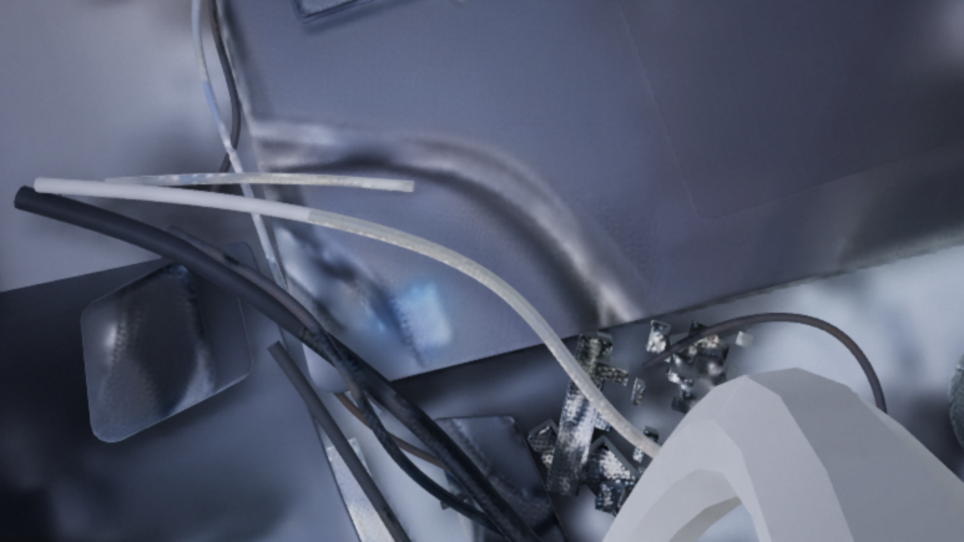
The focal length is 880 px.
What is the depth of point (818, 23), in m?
0.241
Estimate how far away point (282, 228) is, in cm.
24.7
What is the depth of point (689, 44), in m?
0.242
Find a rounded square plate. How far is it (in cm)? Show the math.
Position in the image: (155, 354)
Edge pixels: (126, 284), (187, 408)
Size in pixels = √((187 - 126)² + (408 - 284)²) = 138 px
Actual size ≈ 3.6 cm
Depth = focal length × actual size / size in pixels = 880 × 3.6 / 138 = 23.0 cm
